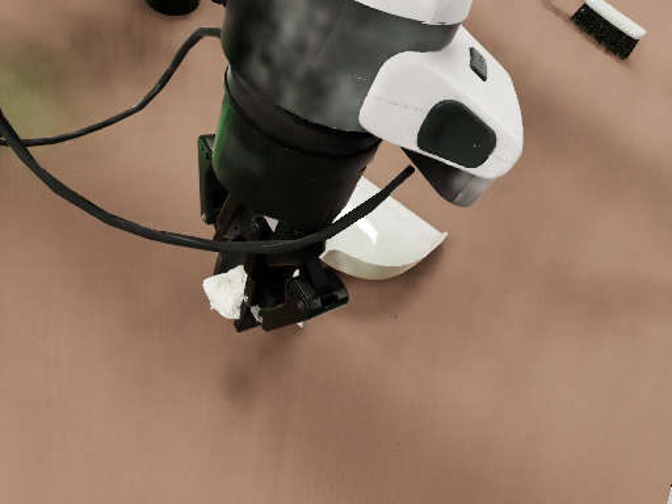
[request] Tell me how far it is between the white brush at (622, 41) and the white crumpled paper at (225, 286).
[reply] 1040 millimeters
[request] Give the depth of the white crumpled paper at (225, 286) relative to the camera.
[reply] 317 millimeters
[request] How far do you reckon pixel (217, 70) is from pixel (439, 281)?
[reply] 478 millimeters
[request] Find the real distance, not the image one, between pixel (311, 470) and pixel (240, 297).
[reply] 294 millimeters
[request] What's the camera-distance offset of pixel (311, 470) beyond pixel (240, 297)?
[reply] 206 millimeters
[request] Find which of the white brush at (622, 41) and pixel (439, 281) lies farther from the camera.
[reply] the white brush at (622, 41)
